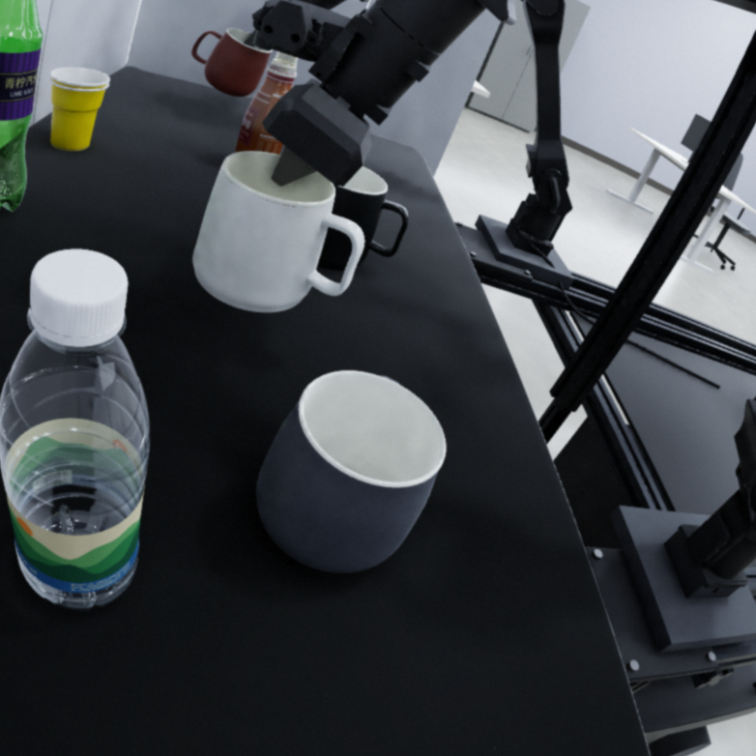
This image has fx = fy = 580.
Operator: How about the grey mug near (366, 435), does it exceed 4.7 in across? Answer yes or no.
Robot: no
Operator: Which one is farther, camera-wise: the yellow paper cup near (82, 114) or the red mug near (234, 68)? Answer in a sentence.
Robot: The red mug is farther.
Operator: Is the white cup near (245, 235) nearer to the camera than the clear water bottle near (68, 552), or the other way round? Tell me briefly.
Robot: The clear water bottle, I think.
